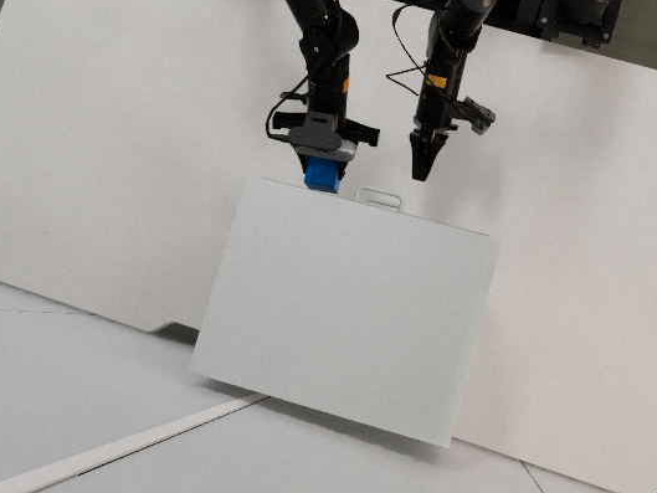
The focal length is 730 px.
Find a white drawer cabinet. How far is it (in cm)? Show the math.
Position in the image: (358, 335)
Endpoints: (221, 261), (476, 337)
Apparent size = sqrt((476 - 221)^2 + (337 - 261)^2) = 266 px
Actual size ≈ 33.9 cm
Depth = focal length * actual size / apparent size = 730 * 33.9 / 266 = 93.0 cm
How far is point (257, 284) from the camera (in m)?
0.934
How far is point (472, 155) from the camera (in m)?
1.272
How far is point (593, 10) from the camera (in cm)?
116.3
